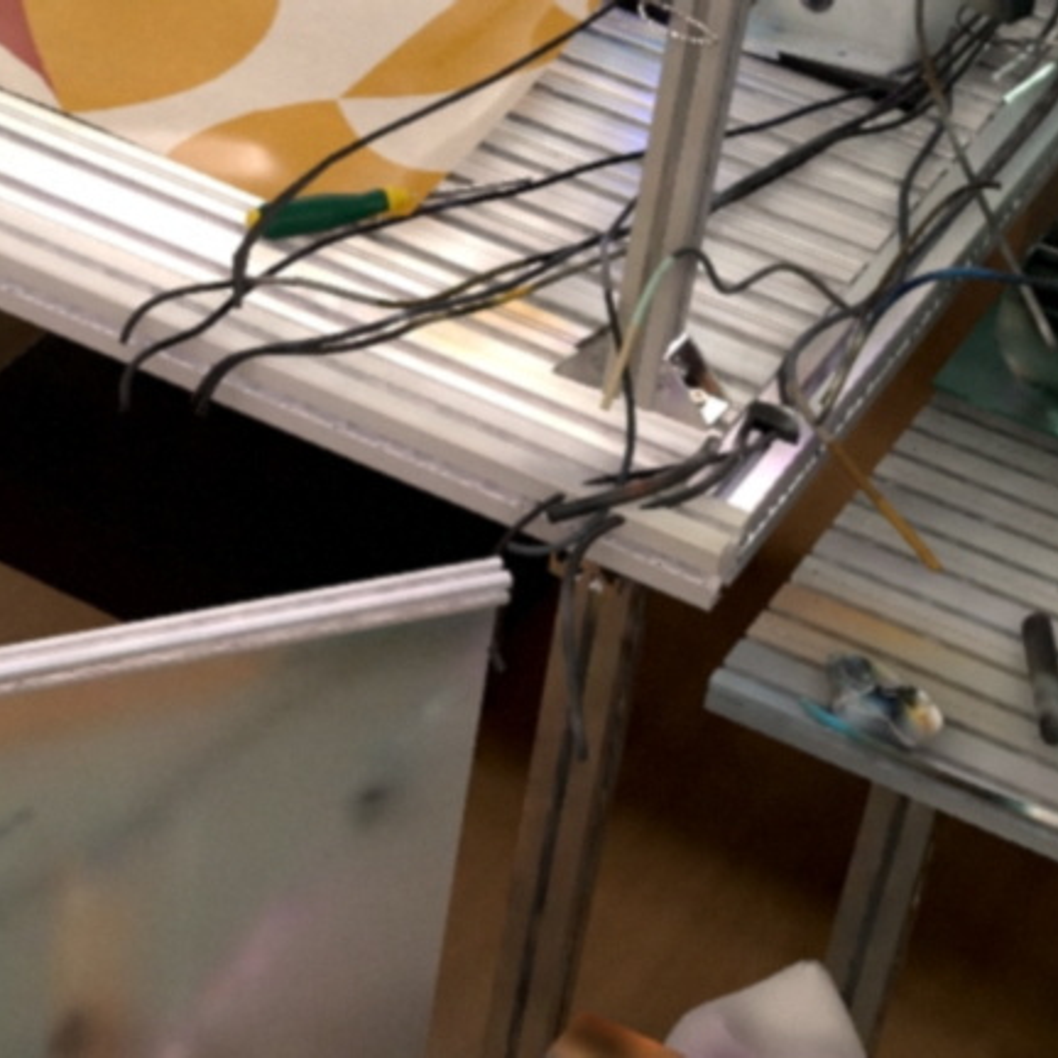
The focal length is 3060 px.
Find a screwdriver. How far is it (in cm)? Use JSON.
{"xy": [385, 199], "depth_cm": 171.6}
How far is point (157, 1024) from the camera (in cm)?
168.7
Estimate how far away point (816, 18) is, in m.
1.902
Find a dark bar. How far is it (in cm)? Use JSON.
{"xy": [1042, 637], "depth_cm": 154.7}
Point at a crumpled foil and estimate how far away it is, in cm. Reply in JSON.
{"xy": [880, 718], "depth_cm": 148.8}
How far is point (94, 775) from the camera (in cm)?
154.2
